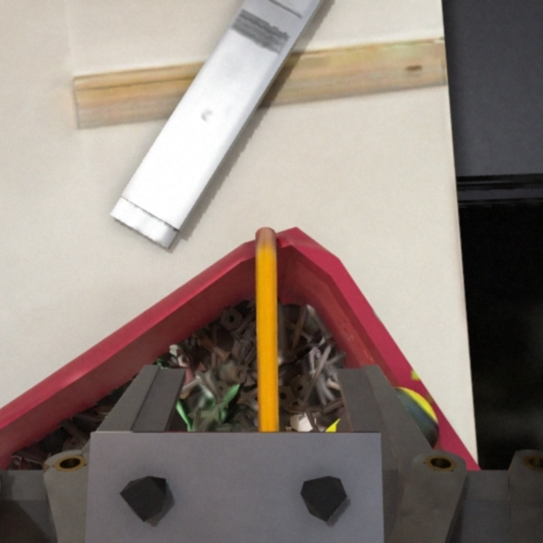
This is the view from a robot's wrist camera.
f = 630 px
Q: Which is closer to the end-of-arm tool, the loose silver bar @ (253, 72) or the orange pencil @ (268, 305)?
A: The orange pencil.
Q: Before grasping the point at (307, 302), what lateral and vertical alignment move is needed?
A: 0.018 m right, 0.006 m up.
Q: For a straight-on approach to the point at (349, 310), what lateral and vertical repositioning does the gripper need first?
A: 0.032 m right, 0.013 m up.
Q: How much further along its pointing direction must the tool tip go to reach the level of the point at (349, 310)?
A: 0.049 m.
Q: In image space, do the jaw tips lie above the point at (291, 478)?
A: Yes.
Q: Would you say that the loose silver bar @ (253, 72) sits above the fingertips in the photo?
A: Yes.
